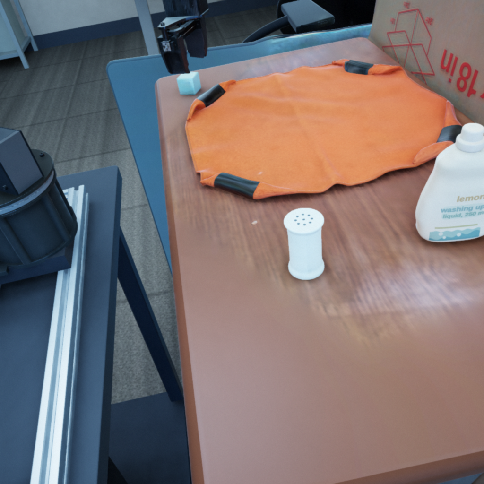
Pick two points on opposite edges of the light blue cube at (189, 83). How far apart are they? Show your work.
True span ≈ 3.4 cm
Edge pixels: (178, 86), (200, 81)
Apparent span = √((200 − 178)² + (86 − 81)²) = 23 px
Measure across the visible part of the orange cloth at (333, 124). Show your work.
True span ≈ 30.8 cm
Edge pixels: (190, 153), (450, 102)
Apparent span = √((450 − 190)² + (153 − 102)²) = 265 px
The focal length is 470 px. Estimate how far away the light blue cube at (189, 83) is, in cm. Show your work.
Distance from the camera = focal length × true span ÷ apparent span = 470 × 3.4 ÷ 23 = 69.5 cm
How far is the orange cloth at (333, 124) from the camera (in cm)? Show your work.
Distance from the camera = focal length × true span ÷ apparent span = 470 × 30.8 ÷ 265 = 54.6 cm
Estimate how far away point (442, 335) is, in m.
0.31
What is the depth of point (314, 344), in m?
0.32
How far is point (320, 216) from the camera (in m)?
0.34
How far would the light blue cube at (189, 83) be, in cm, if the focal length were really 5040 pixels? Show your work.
Distance from the camera = focal length × true span ÷ apparent span = 5040 × 3.4 ÷ 23 = 745.0 cm
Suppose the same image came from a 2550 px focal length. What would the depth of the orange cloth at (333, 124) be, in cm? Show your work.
Distance from the camera = focal length × true span ÷ apparent span = 2550 × 30.8 ÷ 265 = 296.4 cm
